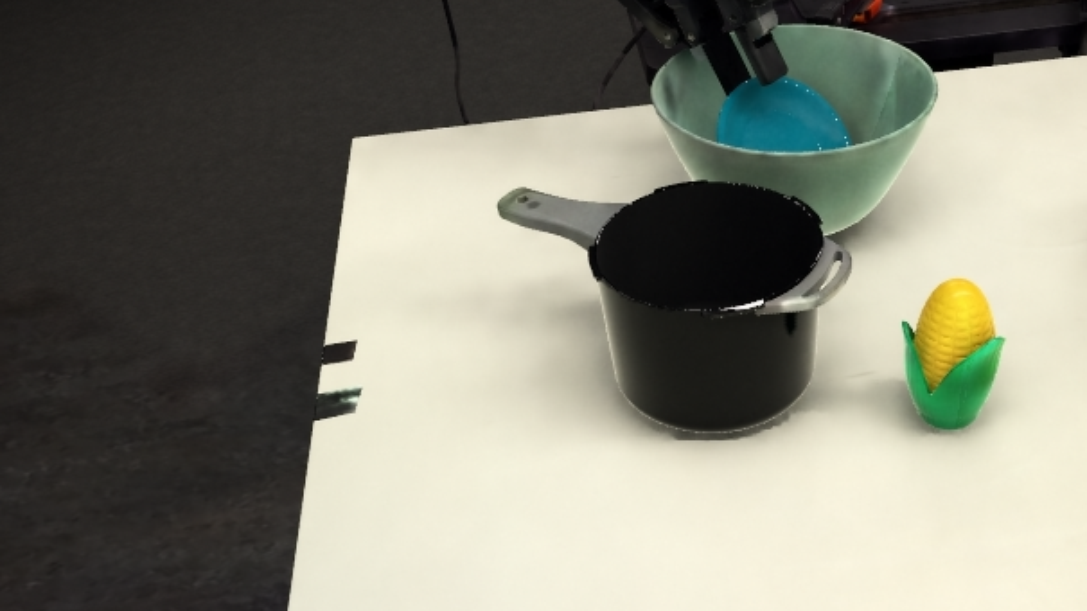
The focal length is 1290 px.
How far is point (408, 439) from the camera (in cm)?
64.3
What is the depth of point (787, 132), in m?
0.79
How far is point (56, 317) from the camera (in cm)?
208.8
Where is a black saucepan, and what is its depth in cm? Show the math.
Pixel: (699, 283)
Endpoints: (672, 185), (682, 429)
Size in the image = √((682 − 672)² + (429 − 185)²) = 244 px
True size ≈ 13.0 cm
Depth = focal length × true size ÷ size in the image = 1290 × 13.0 ÷ 244 = 68.7 cm
